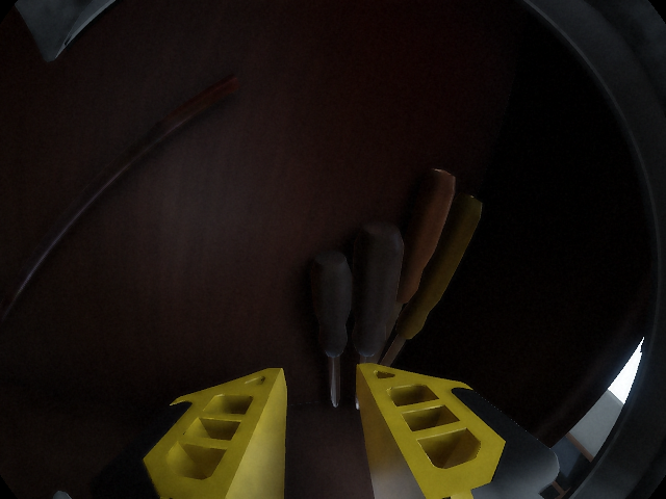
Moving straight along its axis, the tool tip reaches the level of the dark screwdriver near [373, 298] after 0.027 metres.
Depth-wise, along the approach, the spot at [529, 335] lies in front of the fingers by 0.006 metres.
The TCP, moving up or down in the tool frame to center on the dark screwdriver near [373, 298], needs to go 0.016 metres up.
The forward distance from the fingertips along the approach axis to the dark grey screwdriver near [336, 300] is 0.023 metres.
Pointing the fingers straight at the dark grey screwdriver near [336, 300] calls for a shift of 0.007 metres to the right and 0.017 metres up.
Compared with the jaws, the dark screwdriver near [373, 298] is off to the right.
